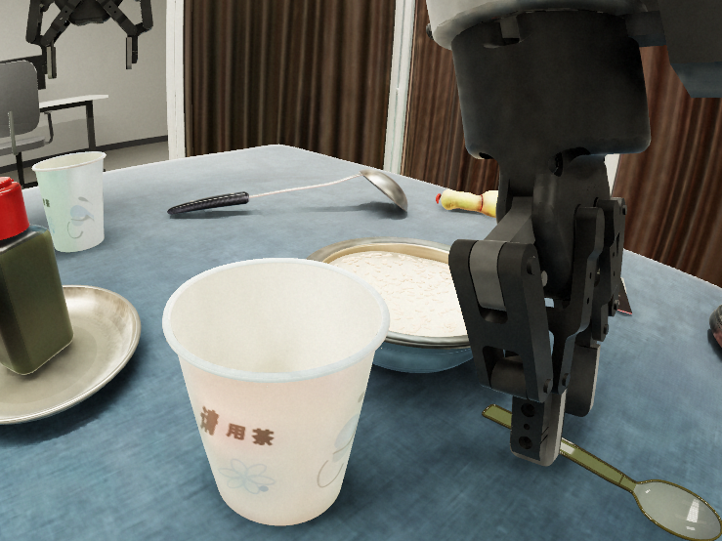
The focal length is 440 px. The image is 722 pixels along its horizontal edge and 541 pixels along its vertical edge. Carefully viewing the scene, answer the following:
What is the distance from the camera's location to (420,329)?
0.783ft

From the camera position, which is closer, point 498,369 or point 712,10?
point 712,10

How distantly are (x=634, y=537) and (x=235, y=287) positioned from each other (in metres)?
0.197

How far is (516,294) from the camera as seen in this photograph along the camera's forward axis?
0.119 m

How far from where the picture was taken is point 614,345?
279mm

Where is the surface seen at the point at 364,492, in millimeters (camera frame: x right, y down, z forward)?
(3, 89, 164)

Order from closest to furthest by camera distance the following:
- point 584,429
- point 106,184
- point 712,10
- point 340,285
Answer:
point 712,10 < point 340,285 < point 584,429 < point 106,184

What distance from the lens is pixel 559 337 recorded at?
5.83 inches

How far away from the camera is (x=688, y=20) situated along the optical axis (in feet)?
0.258

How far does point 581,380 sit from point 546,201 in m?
0.108

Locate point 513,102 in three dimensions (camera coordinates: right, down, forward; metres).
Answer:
(0.050, -0.054, 0.130)

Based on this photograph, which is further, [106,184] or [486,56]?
[106,184]

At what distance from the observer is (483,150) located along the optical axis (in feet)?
0.487

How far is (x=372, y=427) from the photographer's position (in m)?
0.199

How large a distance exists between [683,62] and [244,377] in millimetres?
137

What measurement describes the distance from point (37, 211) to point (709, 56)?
0.606 meters

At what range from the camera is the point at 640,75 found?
0.124 metres
